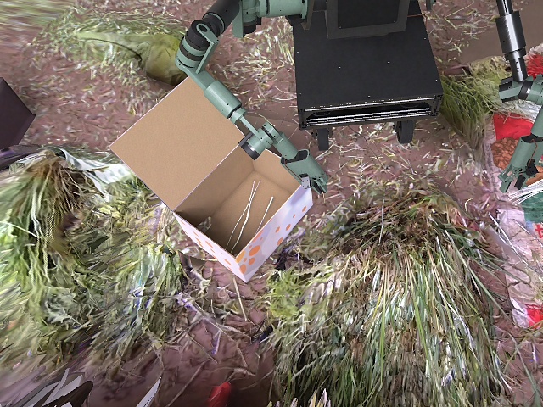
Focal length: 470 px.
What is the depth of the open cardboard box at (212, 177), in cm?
176.4
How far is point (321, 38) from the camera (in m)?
1.903
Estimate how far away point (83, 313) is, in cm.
173.2
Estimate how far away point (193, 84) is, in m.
1.791
